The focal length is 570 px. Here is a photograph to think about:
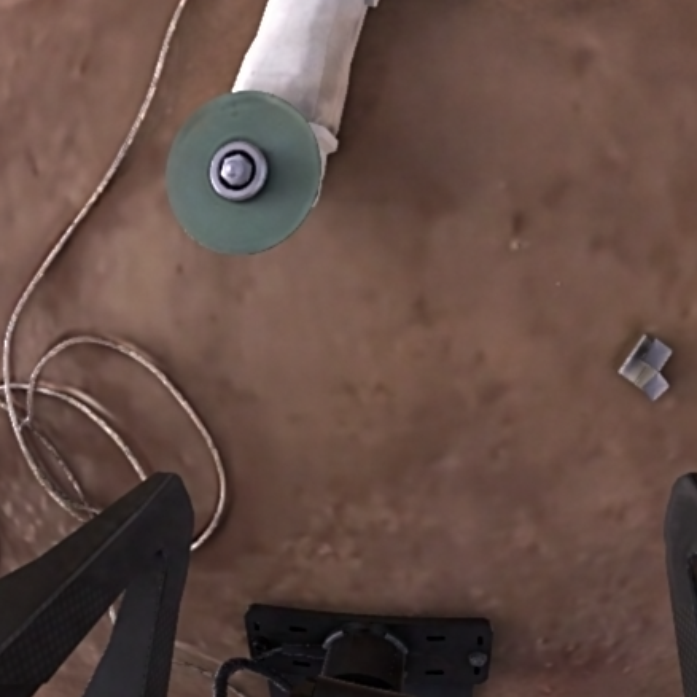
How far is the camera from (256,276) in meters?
0.394

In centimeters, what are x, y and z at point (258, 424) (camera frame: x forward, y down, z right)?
(41.5, 5.6, -6.7)

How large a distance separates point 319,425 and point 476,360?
0.399 feet

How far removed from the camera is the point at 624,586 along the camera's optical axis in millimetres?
400

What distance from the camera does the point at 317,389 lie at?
403 mm

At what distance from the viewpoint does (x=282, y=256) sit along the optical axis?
1.276ft

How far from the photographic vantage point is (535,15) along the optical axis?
33.0cm

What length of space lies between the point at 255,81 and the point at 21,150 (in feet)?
0.809

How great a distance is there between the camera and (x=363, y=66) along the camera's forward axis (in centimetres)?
35.6

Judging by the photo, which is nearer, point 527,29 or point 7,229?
point 527,29

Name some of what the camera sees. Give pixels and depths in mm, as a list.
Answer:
- white power cord [193,546]: 438 mm
- small silver metal bracket [646,360]: 346 mm
- white angle grinder [276,174]: 292 mm

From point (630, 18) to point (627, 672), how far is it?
1.813 feet

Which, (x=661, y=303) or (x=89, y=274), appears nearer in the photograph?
(x=661, y=303)

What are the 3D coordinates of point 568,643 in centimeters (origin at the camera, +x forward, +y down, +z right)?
(41.7, 26.1, 17.7)

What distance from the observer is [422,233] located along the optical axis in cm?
37.2

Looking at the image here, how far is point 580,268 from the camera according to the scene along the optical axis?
360 mm

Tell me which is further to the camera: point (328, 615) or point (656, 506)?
point (328, 615)

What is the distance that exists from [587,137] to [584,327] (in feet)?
0.436
